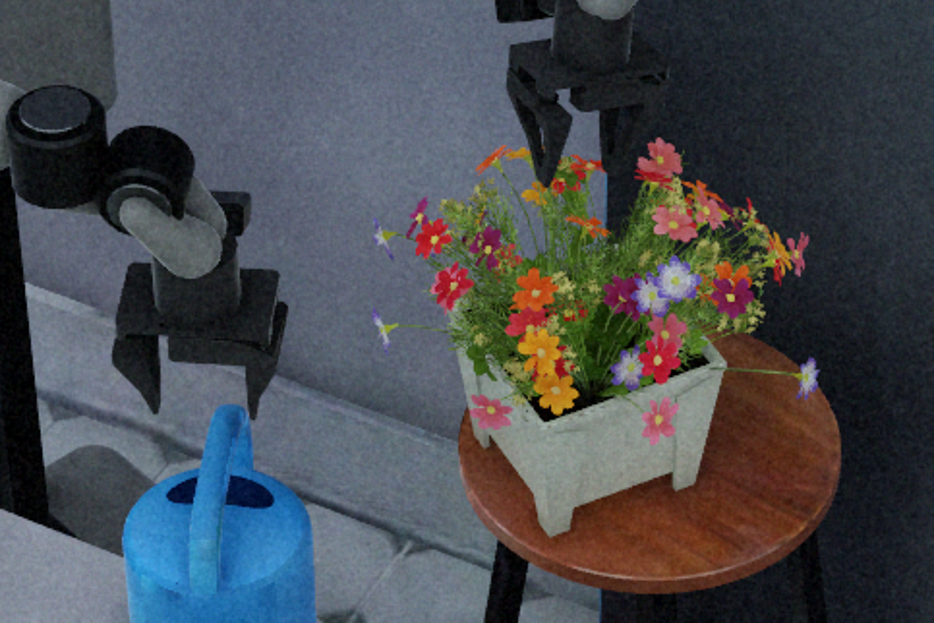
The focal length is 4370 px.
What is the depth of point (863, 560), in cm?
373.5
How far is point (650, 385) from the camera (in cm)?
328.5
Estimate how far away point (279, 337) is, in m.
2.883
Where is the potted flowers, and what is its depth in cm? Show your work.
Position in the image: (596, 416)
Opposite edges: (466, 400), (728, 205)
Size in pixels = √((728 - 466)² + (400 - 205)²) = 327 px
Actual size ≈ 25.5 cm
Distance from the camera = focal length × actual size / size in pixels = 4370 × 25.5 / 327 = 340.8 cm
